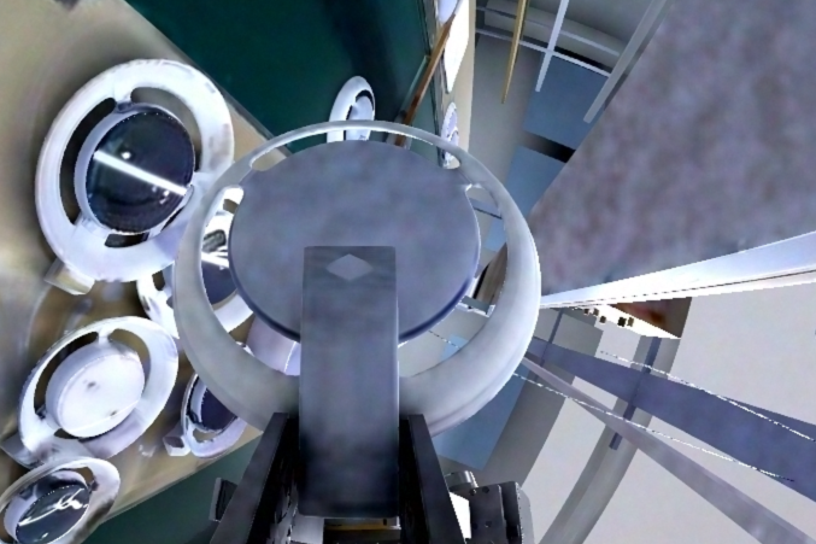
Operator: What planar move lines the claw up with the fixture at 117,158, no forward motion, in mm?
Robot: left 129, then up 95
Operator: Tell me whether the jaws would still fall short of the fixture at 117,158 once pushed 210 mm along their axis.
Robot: No.
